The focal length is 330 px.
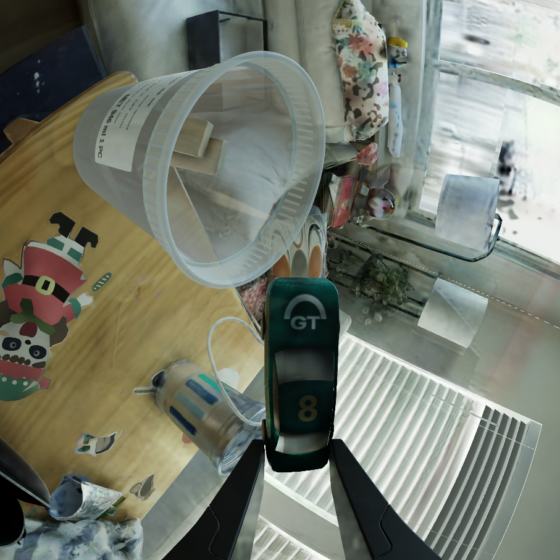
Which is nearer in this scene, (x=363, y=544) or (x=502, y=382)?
(x=363, y=544)

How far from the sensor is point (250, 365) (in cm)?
53.1

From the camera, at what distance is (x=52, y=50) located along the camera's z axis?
1.476 ft

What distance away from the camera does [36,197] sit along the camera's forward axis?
17.6 centimetres

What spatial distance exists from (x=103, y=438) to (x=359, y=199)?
4.876ft

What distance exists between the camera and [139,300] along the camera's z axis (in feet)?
0.955

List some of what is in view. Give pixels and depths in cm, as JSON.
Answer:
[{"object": "white panel", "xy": [459, 307], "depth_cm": 135.8}, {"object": "clear plastic container", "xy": [234, 225], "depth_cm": 20.6}, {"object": "flowered cushion", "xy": [362, 113], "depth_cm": 111.8}, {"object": "potted plant", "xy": [372, 276], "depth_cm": 163.6}]

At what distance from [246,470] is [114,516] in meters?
0.470

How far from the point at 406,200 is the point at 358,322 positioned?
0.750 m

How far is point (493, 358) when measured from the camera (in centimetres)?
149.3

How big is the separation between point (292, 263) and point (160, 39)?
96.0 cm

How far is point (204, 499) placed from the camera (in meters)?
1.049

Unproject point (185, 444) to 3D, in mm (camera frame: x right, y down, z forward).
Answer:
(-149, 257, 457)

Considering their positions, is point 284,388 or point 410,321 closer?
point 284,388

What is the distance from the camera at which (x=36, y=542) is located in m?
0.218

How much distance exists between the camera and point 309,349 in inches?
4.16

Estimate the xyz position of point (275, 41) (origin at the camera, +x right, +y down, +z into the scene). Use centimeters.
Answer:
(-2.5, -89.9, 101.6)

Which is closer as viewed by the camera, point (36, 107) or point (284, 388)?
point (284, 388)
